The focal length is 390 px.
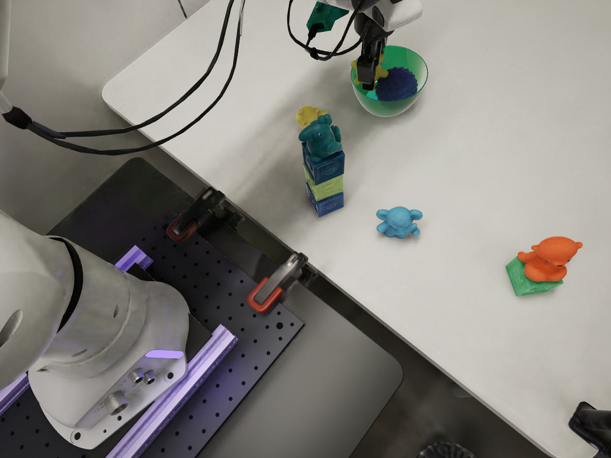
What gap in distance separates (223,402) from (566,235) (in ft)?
2.083

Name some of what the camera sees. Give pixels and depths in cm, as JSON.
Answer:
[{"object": "light blue toy", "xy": [399, 220], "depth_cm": 64.9}, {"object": "orange toy", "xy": [554, 259], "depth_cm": 56.6}, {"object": "teal toy", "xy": [316, 136], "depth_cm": 57.7}, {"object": "dark blue block", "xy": [330, 166], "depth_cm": 63.2}]

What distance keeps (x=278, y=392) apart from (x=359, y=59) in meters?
0.565

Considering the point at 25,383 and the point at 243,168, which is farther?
the point at 243,168

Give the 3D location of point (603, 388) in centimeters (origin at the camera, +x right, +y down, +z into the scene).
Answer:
(44.6, 24.0, 59.4)

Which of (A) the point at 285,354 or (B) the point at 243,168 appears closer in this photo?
(A) the point at 285,354

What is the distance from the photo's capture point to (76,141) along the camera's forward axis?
3.302ft

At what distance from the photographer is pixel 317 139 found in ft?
1.904

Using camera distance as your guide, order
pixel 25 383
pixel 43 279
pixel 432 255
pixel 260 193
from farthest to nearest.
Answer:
1. pixel 260 193
2. pixel 432 255
3. pixel 25 383
4. pixel 43 279

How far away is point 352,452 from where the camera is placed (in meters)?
0.499

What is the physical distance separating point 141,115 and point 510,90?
82.4 cm

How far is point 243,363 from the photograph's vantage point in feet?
1.782

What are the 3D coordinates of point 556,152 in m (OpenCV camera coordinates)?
(0.486, -0.149, 0.765)

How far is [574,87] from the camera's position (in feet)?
2.699

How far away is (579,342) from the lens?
24.55 inches

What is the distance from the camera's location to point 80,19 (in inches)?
33.22

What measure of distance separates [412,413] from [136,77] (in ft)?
3.893

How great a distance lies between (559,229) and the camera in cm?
70.2
